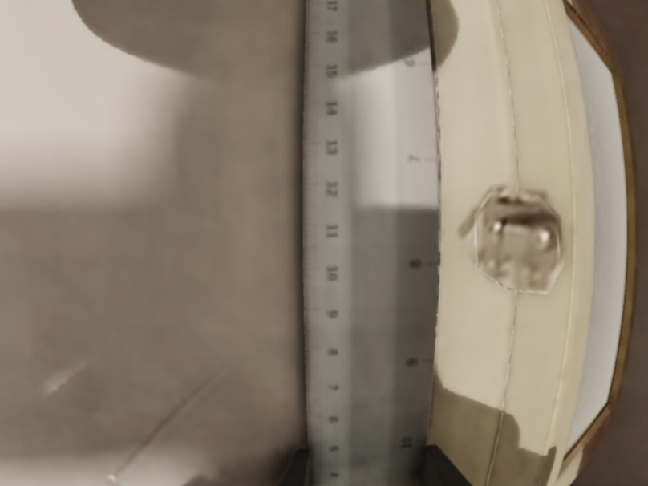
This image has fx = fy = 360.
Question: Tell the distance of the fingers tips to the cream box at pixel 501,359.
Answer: 48 mm

